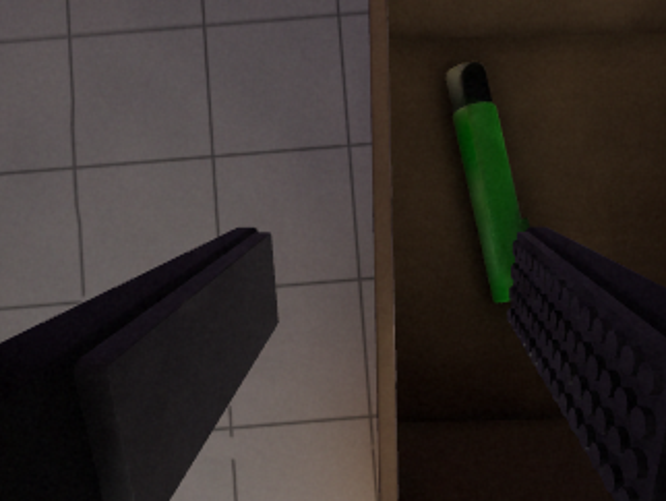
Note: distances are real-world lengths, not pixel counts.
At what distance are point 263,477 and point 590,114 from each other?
1188 mm

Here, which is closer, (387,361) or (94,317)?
(94,317)

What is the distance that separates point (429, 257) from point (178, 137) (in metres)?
1.239

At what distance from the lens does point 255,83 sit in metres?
1.373

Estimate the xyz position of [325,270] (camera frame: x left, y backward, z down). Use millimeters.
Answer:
(6, -1274, 58)

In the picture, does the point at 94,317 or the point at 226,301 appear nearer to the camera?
the point at 94,317

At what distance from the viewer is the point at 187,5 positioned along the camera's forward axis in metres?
1.428

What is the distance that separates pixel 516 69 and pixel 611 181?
0.236 ft

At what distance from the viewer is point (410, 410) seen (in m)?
0.231

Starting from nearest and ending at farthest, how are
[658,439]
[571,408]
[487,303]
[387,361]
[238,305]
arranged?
[658,439] → [571,408] → [238,305] → [387,361] → [487,303]

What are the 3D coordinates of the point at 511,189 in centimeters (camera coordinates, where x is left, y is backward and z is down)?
(-8.3, -22.6, -2.6)

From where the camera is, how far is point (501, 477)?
0.138 m

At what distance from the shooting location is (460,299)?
237mm

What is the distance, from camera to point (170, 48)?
4.644 ft

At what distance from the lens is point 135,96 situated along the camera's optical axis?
1.407 m

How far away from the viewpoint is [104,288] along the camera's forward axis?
4.388 ft

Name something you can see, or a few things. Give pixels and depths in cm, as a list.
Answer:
- green pen [485, 154]: 22.7 cm

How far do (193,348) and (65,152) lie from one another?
1504mm
